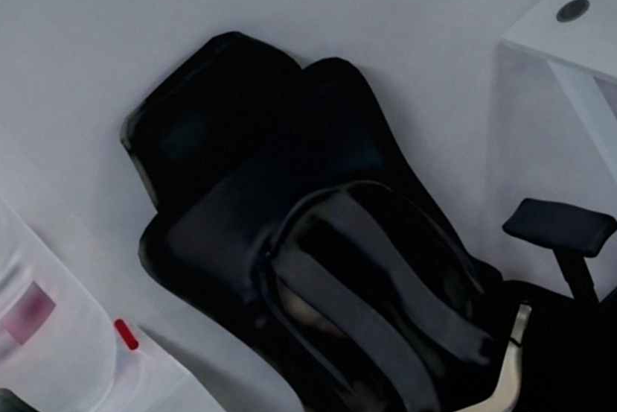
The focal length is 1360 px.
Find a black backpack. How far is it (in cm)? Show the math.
Pixel: (333, 271)
Edge pixels: (301, 199), (448, 382)
Apparent span = √((448 - 301)² + (382 - 199)²) = 235 px
True span ≈ 42.7 cm
Distance from the camera = focal length × true span / apparent span = 1360 × 42.7 / 235 = 247.1 cm
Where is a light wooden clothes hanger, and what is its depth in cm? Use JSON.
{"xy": [510, 375], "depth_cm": 238.4}
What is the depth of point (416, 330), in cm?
242.0
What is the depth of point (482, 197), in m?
2.767
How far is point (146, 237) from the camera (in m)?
2.331
